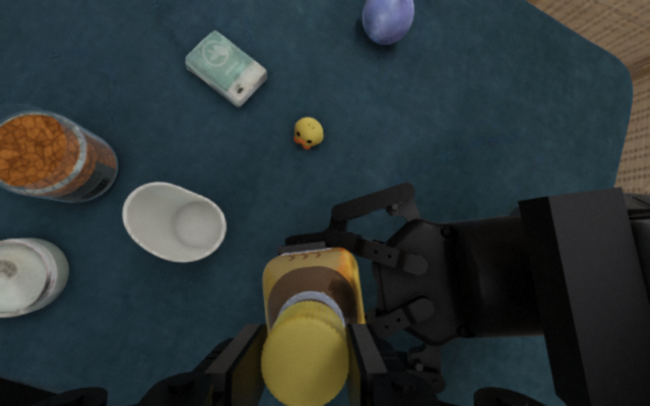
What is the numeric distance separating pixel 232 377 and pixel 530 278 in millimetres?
153

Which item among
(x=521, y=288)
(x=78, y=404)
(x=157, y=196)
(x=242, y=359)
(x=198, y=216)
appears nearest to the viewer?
(x=78, y=404)

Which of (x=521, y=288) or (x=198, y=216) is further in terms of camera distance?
(x=198, y=216)

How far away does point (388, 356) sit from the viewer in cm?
8.0

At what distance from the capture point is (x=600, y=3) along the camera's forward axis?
680 millimetres

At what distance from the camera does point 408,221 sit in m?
0.190

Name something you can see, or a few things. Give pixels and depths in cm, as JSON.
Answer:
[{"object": "yellow toy duck", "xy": [308, 133], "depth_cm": 30.5}]

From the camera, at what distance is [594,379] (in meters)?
0.102

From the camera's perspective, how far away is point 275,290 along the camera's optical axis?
0.472 feet

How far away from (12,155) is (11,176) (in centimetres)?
1.7

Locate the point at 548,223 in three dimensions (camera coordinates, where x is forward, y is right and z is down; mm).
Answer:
(112, 92, 9)

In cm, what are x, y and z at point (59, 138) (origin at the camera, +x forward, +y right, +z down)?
(22.8, -22.2, -5.4)

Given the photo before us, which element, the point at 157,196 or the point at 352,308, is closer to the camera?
the point at 352,308

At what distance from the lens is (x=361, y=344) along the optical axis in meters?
0.079

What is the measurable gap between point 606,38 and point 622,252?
1.079 m

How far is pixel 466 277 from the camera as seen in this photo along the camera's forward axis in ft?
0.512

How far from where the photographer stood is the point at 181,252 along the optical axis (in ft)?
0.813

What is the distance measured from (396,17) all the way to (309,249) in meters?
0.291
